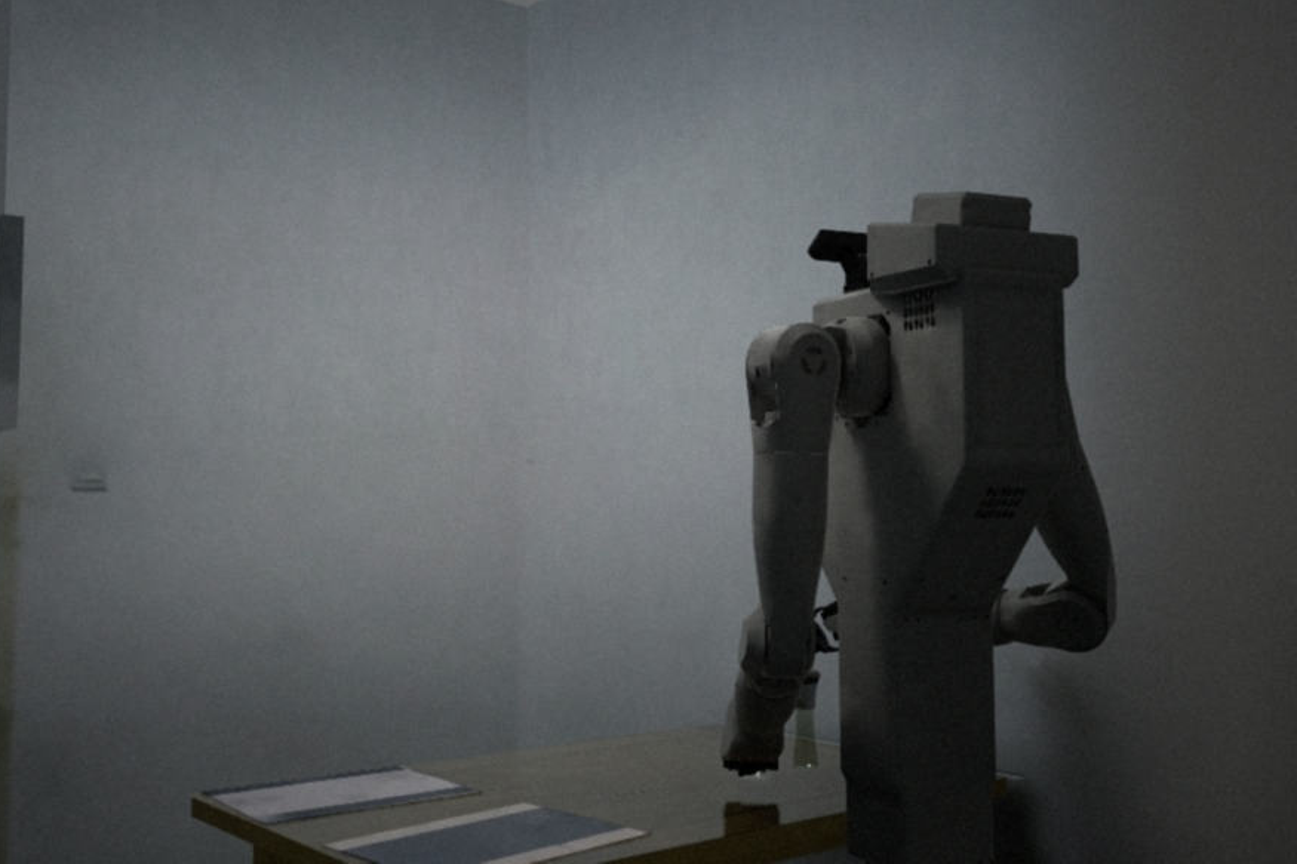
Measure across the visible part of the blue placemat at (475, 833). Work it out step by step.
True span ≈ 44.4 cm
Edges: (375, 833), (650, 833)
Apparent span = 650 - 375 = 275 px
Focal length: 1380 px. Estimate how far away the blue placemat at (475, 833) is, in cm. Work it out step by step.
Depth = focal length * true span / apparent span = 1380 * 44.4 / 275 = 222.8 cm
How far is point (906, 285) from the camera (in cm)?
201.4
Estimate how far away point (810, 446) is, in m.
2.044
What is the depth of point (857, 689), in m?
2.136
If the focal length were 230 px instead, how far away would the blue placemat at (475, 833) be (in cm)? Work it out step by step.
Depth = focal length * true span / apparent span = 230 * 44.4 / 275 = 37.1 cm
